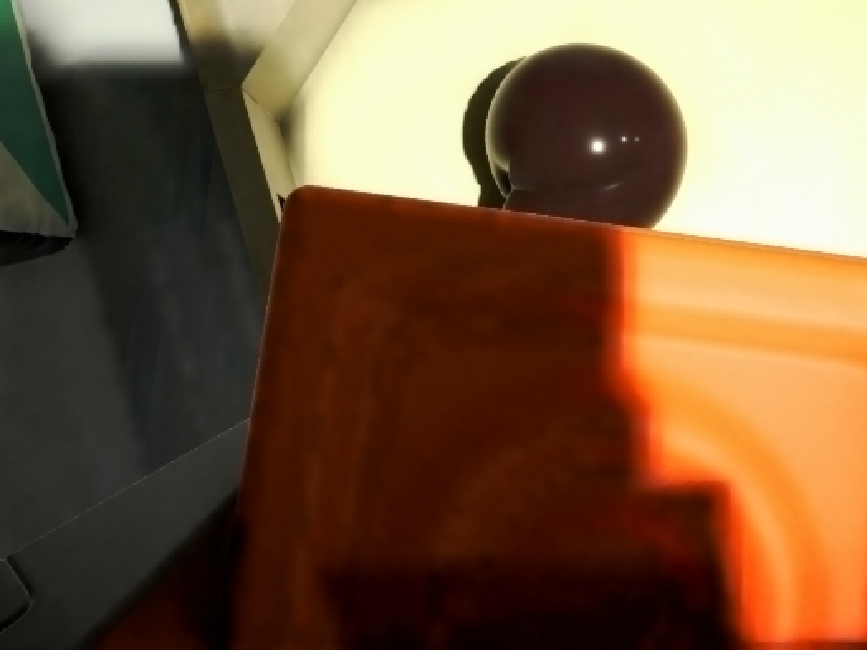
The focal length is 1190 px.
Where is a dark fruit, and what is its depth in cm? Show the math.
Position in the image: (555, 108)
Endpoints: (488, 118), (687, 145)
Apparent size = √((687 − 488)² + (145 − 118)²) = 201 px
True size ≈ 4.8 cm
Depth = focal length × true size ÷ apparent size = 1190 × 4.8 ÷ 201 = 28.4 cm
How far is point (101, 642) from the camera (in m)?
0.064
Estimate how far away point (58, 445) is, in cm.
31.7
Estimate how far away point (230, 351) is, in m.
0.319
